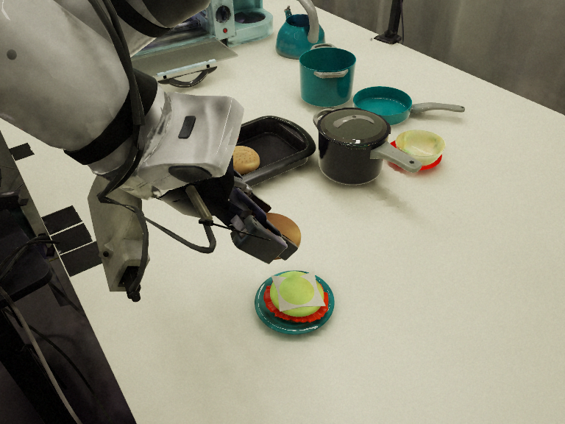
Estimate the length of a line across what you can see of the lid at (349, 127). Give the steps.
Real span ≈ 11.1 cm
Edges: (318, 127), (389, 127)
Span in pixels = 389 − 318 = 71 px
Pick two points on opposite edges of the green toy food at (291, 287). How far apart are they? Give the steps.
Real span ≈ 4.2 cm
Edges: (279, 287), (313, 287)
Span in pixels = 313 − 279 = 34 px
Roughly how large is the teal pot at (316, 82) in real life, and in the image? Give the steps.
Real span ≈ 10.9 cm
Edges: (299, 75), (354, 75)
Span in pixels = 354 − 299 = 55 px
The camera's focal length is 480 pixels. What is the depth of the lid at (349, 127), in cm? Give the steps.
Distance = focal length × real span / span in pixels = 480 × 11.1 / 71 = 75.0 cm
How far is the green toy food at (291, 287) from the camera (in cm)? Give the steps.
Distance = focal length × real span / span in pixels = 480 × 4.2 / 34 = 59.3 cm
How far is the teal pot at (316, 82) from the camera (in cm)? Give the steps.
Distance = focal length × real span / span in pixels = 480 × 10.9 / 55 = 95.1 cm
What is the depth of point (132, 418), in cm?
130.7
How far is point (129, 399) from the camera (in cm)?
52.1
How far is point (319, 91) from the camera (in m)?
0.951
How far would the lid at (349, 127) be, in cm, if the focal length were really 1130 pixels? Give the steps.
Distance = focal length × real span / span in pixels = 1130 × 11.1 / 71 = 176.7 cm
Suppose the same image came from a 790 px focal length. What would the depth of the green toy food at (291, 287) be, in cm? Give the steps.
Distance = focal length × real span / span in pixels = 790 × 4.2 / 34 = 97.6 cm
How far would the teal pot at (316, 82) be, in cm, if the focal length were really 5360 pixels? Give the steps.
Distance = focal length × real span / span in pixels = 5360 × 10.9 / 55 = 1062.3 cm
